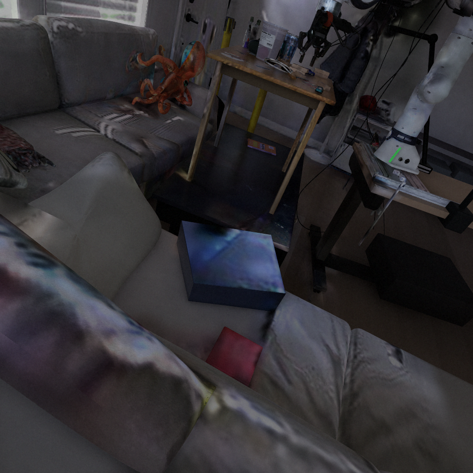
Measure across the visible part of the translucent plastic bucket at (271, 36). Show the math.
Physical size ≈ 9.6 cm
Edge pixels: (260, 39), (280, 47)
Size in pixels = √((280 − 260)² + (47 − 39)²) = 22 px
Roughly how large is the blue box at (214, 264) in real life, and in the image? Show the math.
Physical size ≈ 34.0 cm
Edge pixels: (179, 260), (280, 272)
Size in pixels = √((280 − 179)² + (272 − 260)²) = 102 px
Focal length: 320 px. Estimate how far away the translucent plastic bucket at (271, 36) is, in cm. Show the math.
Depth = focal length × physical size / size in pixels = 320 × 9.6 / 22 = 139.6 cm
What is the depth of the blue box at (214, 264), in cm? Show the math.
Depth = focal length × physical size / size in pixels = 320 × 34.0 / 102 = 106.7 cm
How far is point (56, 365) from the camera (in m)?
0.386
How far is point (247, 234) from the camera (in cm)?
115.0
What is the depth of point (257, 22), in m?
1.551
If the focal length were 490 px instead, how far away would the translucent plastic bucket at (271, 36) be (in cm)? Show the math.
Depth = focal length × physical size / size in pixels = 490 × 9.6 / 22 = 213.8 cm
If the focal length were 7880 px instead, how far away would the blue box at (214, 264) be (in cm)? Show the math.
Depth = focal length × physical size / size in pixels = 7880 × 34.0 / 102 = 2626.7 cm
